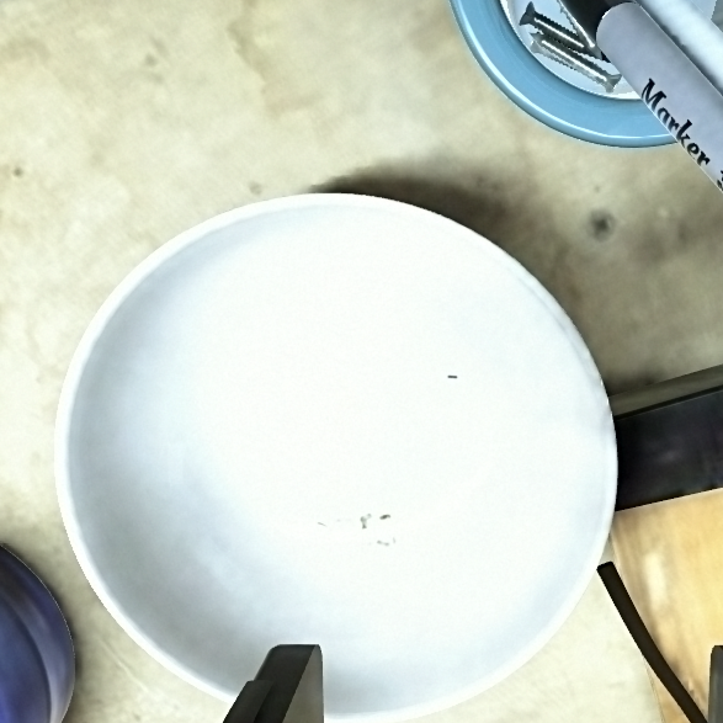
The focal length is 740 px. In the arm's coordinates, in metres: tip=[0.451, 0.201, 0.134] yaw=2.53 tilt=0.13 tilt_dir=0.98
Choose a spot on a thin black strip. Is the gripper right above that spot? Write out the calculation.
Thin black strip: pixel (668, 681)
Spot straight below the gripper: (490, 423)
Gap right in the image ~ 0.053 m
Gap up in the image ~ -0.075 m
Image right, in the arm's axes = (cos(yaw), sin(yaw)) = (cos(2.53), sin(2.53)) = (-0.819, 0.574)
Image up, in the arm's axes = (-sin(yaw), cos(yaw)) = (-0.574, -0.819)
Move = gap right * image right + gap up * image up = 0.053 * (-0.819, 0.574) + (-0.075) * (-0.574, -0.819) = (0.000, 0.092) m
Goal = tip + move = (0.451, 0.201) + (0.000, 0.092) = (0.451, 0.293) m
Distance to move = sqrt(0.000**2 + 0.092**2) = 0.092 m
Lined up (within 0.02 m)? 0.092 >= 0.02, so no
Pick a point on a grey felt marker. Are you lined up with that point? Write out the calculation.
Grey felt marker: pixel (697, 125)
Spot straight below the gripper: (490, 423)
Gap right in the image ~ 0.037 m
Gap up in the image ~ 0.082 m
Image right, in the arm's axes = (cos(yaw), sin(yaw)) = (cos(2.53), sin(2.53)) = (-0.819, 0.574)
Image up, in the arm's axes = (-sin(yaw), cos(yaw)) = (-0.574, -0.819)
Move = gap right * image right + gap up * image up = 0.037 * (-0.819, 0.574) + 0.082 * (-0.574, -0.819) = (-0.077, -0.046) m
Goal = tip + move = (0.451, 0.201) + (-0.077, -0.046) = (0.374, 0.155) m
Distance to move = sqrt((-0.077)**2 + (-0.046)**2) = 0.090 m
Lined up (within 0.02 m)? 0.090 >= 0.02, so no
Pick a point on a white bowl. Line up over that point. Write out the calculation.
White bowl: pixel (258, 379)
Spot straight below the gripper: (490, 423)
Gap right in the image ~ -0.072 m
Gap up in the image ~ 0.014 m
Image right, in the arm's axes = (cos(yaw), sin(yaw)) = (cos(2.53), sin(2.53)) = (-0.819, 0.574)
Image up, in the arm's axes = (-sin(yaw), cos(yaw)) = (-0.574, -0.819)
Move = gap right * image right + gap up * image up = -0.072 * (-0.819, 0.574) + 0.014 * (-0.574, -0.819) = (0.051, -0.053) m
Goal = tip + move = (0.451, 0.201) + (0.051, -0.053) = (0.502, 0.148) m
Distance to move = sqrt(0.051**2 + (-0.053)**2) = 0.074 m
Lined up before moving (within 0.02 m)? 0.074 >= 0.02, so no
